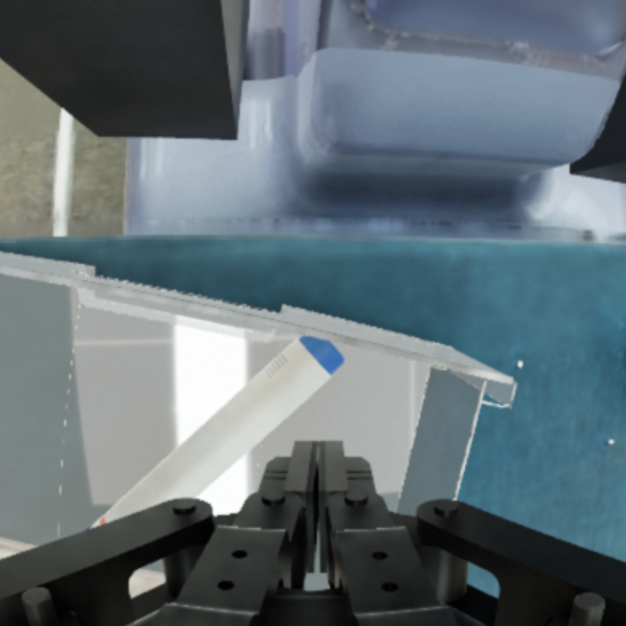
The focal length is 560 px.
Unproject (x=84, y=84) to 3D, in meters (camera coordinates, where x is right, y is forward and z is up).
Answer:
(-0.158, 0.339, 0.154)

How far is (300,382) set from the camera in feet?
0.608

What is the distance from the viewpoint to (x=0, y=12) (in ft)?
0.700

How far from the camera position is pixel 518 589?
0.277ft

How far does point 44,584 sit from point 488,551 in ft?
0.250

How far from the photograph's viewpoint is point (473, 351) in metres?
0.218

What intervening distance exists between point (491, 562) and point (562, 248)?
0.166 meters

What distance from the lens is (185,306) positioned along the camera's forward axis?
0.148m

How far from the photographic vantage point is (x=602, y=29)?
0.304 meters

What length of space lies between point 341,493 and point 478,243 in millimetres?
134

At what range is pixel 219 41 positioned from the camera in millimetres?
269

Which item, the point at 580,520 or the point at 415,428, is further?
the point at 580,520

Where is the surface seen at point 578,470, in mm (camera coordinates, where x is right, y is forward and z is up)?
(120, 229, -73)

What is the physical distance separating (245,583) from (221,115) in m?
0.409

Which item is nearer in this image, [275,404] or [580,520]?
[275,404]

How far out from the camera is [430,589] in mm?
72
